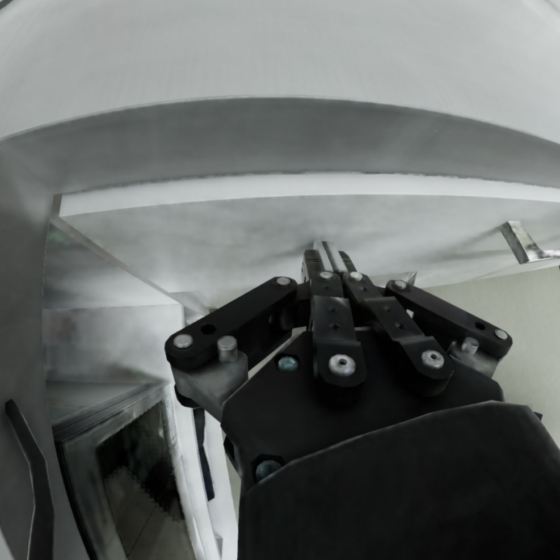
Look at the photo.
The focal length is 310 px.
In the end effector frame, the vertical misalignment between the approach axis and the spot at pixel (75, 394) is 19.5cm down.
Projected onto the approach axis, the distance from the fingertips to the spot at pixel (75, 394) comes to 4.0cm.
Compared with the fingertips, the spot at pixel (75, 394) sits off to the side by 26.7cm left.
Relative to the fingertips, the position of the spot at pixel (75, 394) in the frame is lower.
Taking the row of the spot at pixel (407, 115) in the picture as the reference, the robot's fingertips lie below it.
